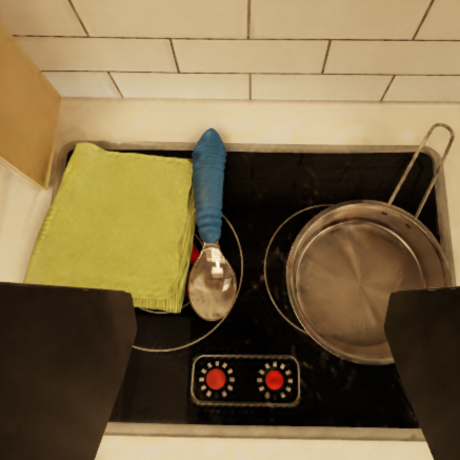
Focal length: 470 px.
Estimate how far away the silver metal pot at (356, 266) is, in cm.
29.3
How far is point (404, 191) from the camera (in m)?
0.319
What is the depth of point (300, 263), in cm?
30.4
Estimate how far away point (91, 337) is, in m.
0.080
